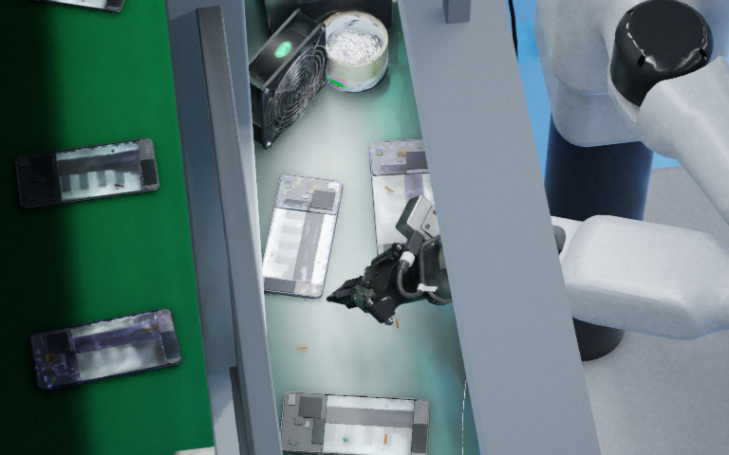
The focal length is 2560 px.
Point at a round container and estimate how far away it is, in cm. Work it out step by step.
Pixel: (350, 52)
Edge pixels: (355, 10), (358, 92)
Size in pixels = √((358 − 355)² + (92 − 10)²) = 82 px
Actual size ≈ 9.9 cm
Depth = focal length × actual size ÷ size in pixels = 2560 × 9.9 ÷ 82 = 309.1 cm
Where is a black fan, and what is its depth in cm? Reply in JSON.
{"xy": [277, 68], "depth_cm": 292.9}
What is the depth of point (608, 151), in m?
3.02
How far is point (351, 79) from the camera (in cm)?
303.4
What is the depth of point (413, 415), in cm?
281.2
